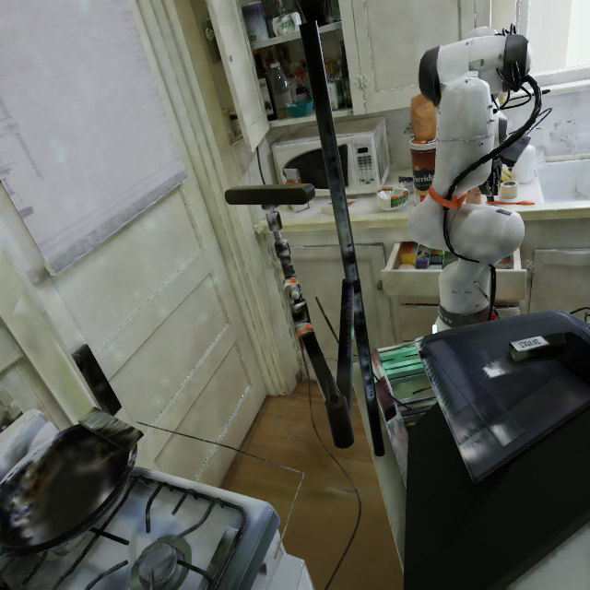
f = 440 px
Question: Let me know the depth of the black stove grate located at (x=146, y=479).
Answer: Approximately 0.80 m

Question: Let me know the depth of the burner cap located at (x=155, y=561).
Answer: Approximately 0.68 m

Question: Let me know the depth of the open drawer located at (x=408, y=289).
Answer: Approximately 1.54 m

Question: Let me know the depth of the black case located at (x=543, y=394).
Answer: Approximately 0.76 m

